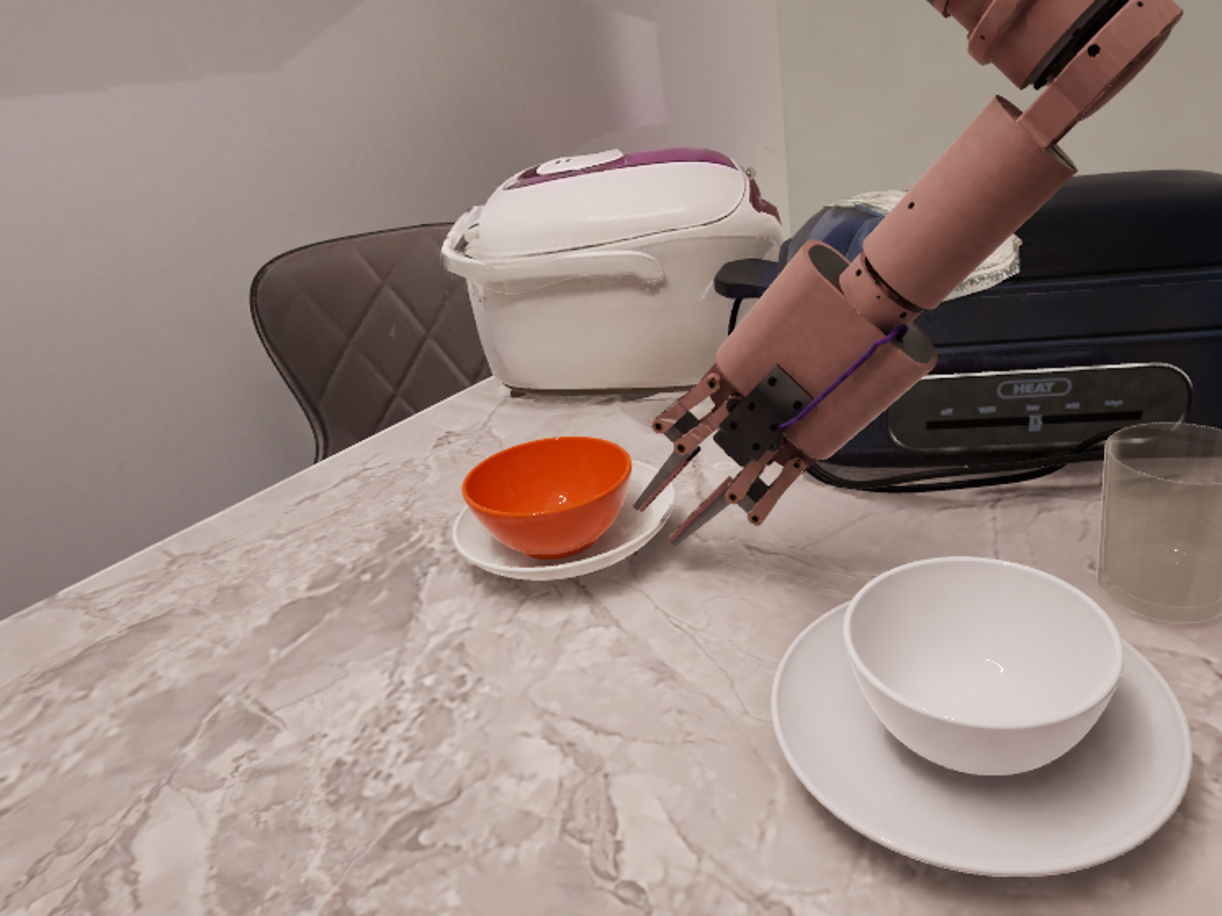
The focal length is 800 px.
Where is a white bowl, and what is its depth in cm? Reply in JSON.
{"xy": [992, 645], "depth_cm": 39.3}
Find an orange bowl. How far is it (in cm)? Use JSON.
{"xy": [557, 484], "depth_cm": 59.6}
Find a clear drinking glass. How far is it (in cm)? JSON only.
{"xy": [1198, 552], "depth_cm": 40.2}
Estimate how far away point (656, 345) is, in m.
0.767
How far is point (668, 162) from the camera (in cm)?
74.9
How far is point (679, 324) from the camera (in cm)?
75.4
